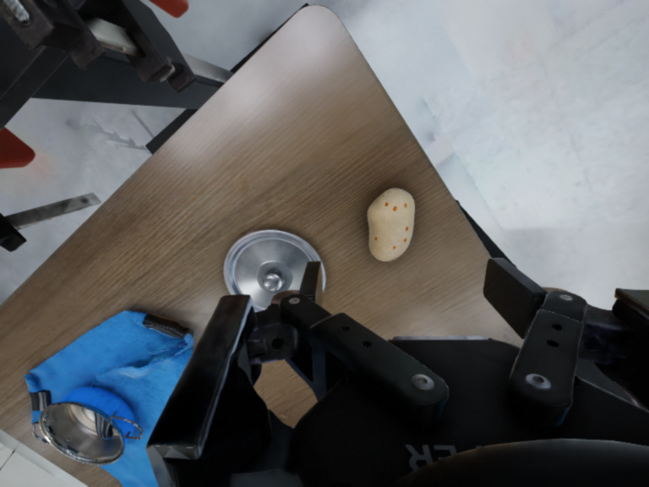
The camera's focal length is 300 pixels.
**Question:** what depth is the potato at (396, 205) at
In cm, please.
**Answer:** 23 centimeters.

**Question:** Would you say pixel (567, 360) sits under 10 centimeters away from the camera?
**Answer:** Yep.

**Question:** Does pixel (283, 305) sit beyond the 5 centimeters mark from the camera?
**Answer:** Yep.

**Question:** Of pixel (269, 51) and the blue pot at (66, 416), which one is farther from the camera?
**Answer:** The blue pot at (66, 416).

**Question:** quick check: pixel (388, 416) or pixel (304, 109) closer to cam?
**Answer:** Pixel (388, 416).

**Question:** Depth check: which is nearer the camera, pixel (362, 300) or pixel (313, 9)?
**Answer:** Pixel (313, 9).

